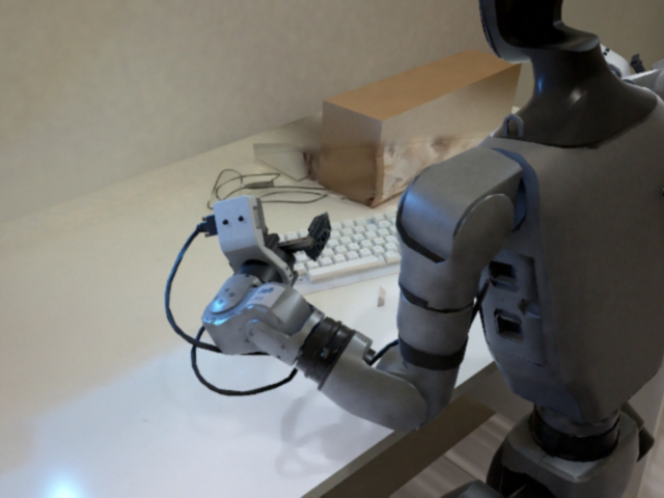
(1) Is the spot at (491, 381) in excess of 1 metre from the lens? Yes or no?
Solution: yes
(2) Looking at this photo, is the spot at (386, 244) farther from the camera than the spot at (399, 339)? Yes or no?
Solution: yes
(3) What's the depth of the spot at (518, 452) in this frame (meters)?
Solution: 0.833
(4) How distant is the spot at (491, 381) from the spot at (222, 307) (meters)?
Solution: 1.253
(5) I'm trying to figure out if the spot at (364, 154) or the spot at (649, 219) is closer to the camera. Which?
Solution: spot at (649, 219)
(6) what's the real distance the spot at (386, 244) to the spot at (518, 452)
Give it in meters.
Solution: 0.363
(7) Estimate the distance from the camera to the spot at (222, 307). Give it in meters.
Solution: 0.771
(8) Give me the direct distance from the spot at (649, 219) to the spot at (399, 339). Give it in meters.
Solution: 0.247
